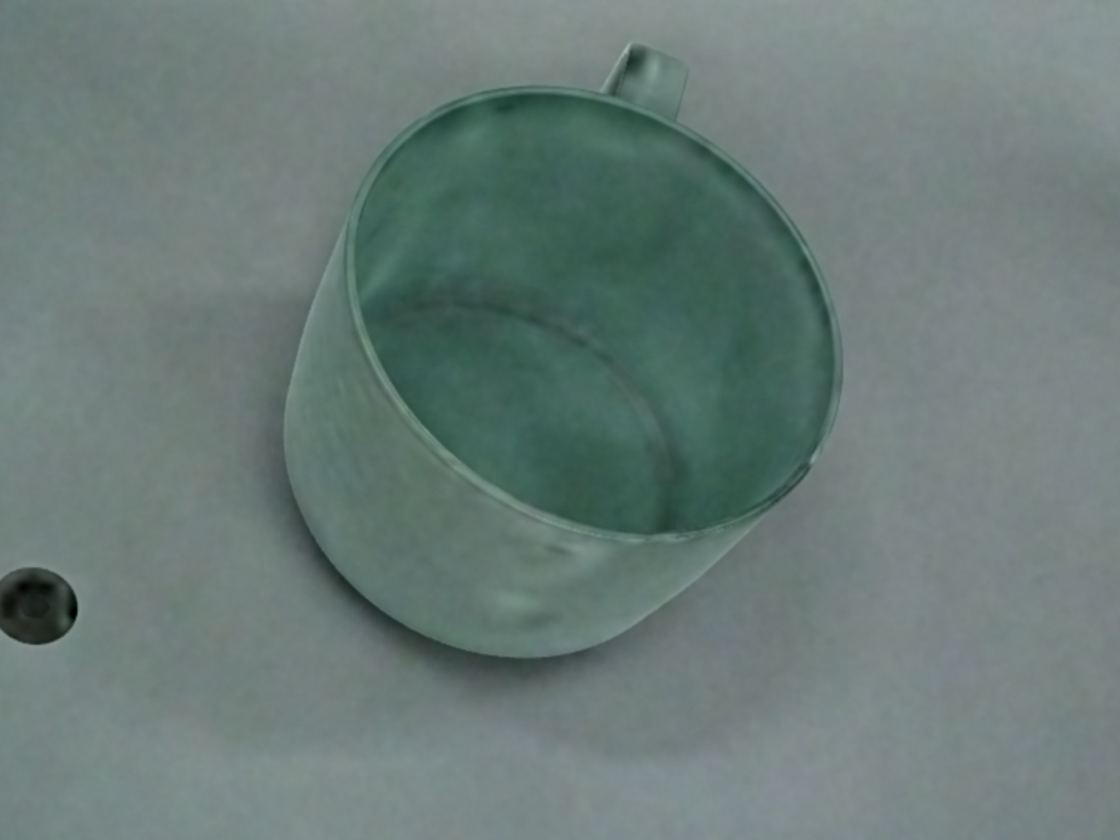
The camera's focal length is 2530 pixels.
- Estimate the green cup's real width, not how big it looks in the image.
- approximately 0.141 meters
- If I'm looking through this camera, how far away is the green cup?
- approximately 0.669 meters
